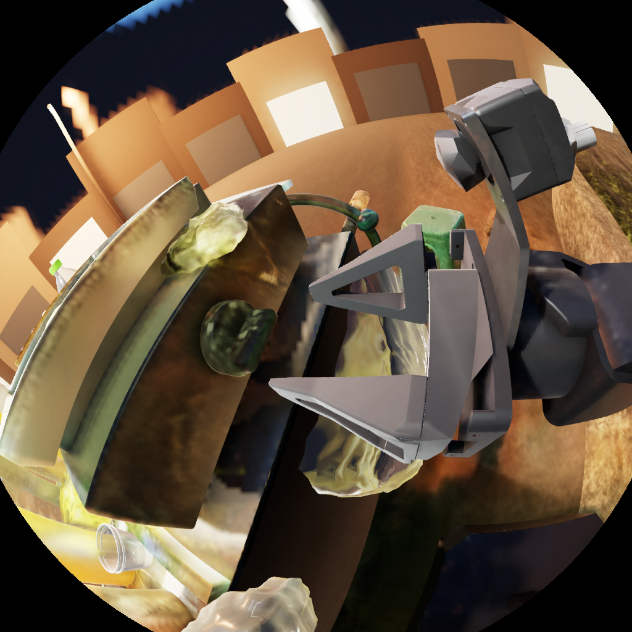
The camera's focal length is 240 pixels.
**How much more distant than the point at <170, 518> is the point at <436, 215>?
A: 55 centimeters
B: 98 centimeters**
B

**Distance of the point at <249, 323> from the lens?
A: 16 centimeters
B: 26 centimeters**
A

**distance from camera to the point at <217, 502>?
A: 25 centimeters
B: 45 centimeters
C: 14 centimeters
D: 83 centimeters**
C

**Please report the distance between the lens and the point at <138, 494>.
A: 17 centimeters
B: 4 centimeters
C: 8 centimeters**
C

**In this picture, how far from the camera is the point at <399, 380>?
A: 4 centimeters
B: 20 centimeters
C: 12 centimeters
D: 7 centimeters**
D

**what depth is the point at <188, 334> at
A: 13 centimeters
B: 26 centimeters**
A

